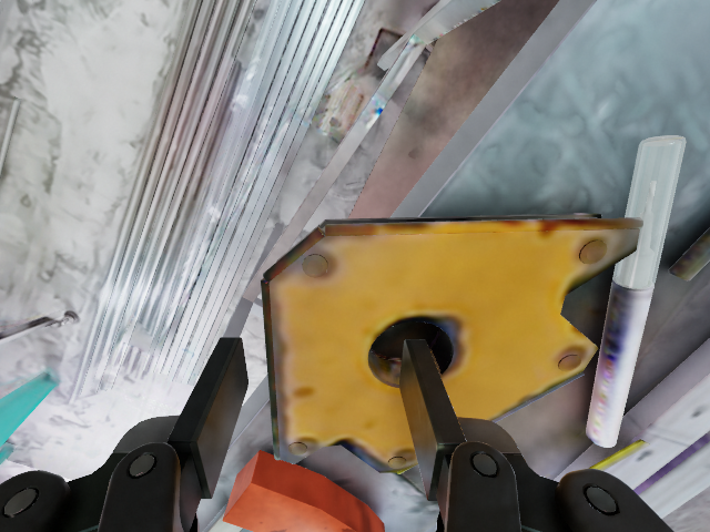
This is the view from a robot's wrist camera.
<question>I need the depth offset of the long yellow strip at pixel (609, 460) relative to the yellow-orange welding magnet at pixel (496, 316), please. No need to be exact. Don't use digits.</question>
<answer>Four centimetres.</answer>
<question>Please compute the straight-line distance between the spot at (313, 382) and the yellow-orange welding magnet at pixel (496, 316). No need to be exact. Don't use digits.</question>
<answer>Six centimetres.</answer>
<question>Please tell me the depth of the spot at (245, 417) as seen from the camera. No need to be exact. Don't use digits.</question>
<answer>Fifteen centimetres.</answer>
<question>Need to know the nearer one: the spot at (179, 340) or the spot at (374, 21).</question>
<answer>The spot at (374, 21).</answer>
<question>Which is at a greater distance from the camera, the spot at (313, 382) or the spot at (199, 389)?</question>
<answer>The spot at (313, 382).</answer>
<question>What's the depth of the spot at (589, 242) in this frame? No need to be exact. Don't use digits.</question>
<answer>Ten centimetres.</answer>
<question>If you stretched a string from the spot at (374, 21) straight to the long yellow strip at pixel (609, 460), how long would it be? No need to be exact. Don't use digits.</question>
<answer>Ninety-two centimetres.</answer>
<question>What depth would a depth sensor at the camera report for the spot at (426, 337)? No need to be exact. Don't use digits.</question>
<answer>Thirteen centimetres.</answer>
